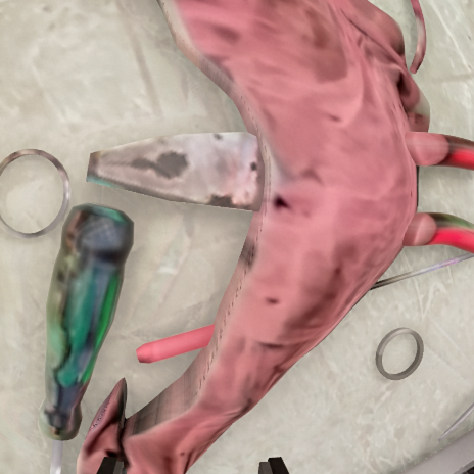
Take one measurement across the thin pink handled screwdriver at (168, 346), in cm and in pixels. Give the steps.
Physical size ≈ 3.7 cm
Edge pixels: (136, 356), (212, 334)
Size in pixels = √((212 − 136)² + (356 − 334)²) = 79 px
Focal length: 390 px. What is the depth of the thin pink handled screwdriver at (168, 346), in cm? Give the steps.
Depth = focal length × physical size / size in pixels = 390 × 3.7 / 79 = 18.3 cm
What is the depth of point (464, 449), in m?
0.180
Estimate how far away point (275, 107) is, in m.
0.147
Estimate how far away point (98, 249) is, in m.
0.151
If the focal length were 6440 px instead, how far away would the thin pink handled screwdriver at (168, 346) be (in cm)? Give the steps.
Depth = focal length × physical size / size in pixels = 6440 × 3.7 / 79 = 301.6 cm
